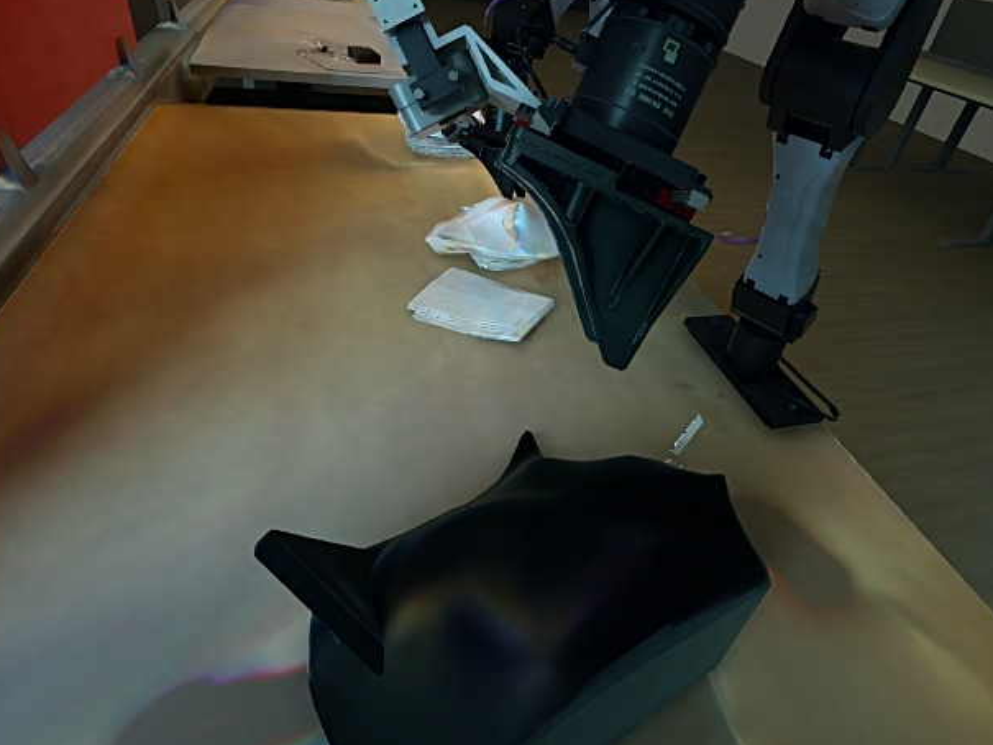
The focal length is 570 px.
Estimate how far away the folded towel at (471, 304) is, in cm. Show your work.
Actual size ≈ 15.9 cm
Endpoints: (423, 289), (533, 325)
Size in pixels = √((533 − 423)² + (325 − 289)²) = 116 px
Depth = focal length × actual size ÷ size in pixels = 570 × 15.9 ÷ 116 = 78.1 cm
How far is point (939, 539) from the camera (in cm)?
151.3
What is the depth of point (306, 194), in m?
1.004
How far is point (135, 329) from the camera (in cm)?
66.3
